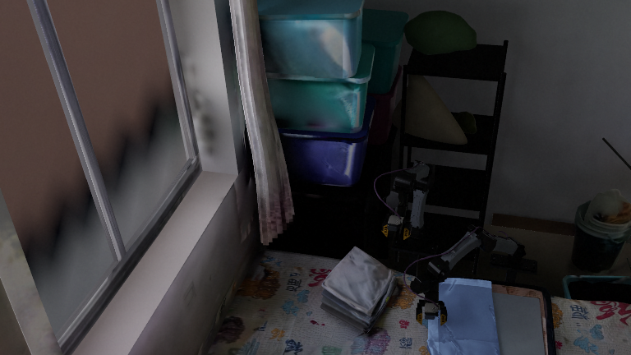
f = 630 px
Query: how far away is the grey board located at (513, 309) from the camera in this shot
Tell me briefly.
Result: 2.72 m from the camera.
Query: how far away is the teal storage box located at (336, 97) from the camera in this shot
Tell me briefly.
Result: 2.64 m from the camera.
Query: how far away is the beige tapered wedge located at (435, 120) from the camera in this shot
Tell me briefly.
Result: 3.03 m from the camera.
